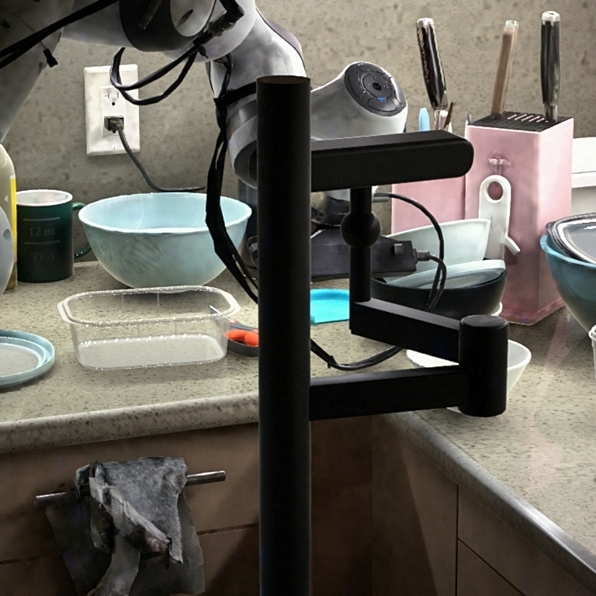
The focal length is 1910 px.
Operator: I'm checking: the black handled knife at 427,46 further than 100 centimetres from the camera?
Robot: yep
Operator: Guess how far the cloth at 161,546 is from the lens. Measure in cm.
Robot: It's about 198 centimetres away.
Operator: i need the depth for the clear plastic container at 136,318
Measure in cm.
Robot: The clear plastic container at 136,318 sits about 221 centimetres away.
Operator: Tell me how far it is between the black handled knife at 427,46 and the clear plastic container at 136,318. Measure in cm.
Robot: 52 centimetres or so.
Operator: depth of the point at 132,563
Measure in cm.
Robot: Depth: 199 centimetres.
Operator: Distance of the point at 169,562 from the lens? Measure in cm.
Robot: It's roughly 205 centimetres from the lens.
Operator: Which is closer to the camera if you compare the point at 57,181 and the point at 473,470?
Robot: the point at 473,470
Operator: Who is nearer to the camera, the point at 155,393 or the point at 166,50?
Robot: The point at 166,50 is nearer.
